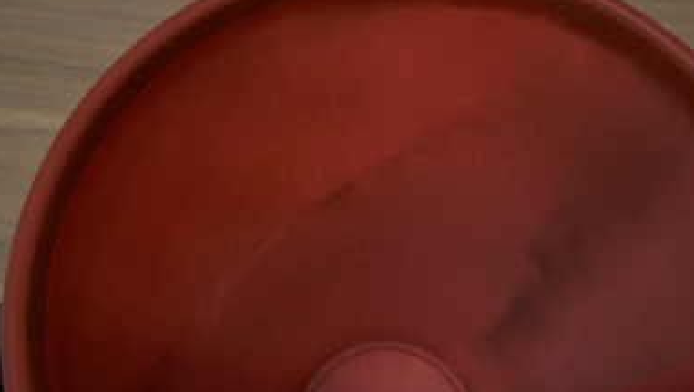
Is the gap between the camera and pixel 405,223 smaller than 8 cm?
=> No.
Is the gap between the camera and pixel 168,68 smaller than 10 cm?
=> Yes.
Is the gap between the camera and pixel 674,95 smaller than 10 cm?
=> Yes.
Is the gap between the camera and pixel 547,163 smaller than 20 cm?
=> Yes.
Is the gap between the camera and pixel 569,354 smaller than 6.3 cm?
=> No.
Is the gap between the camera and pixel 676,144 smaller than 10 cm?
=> Yes.
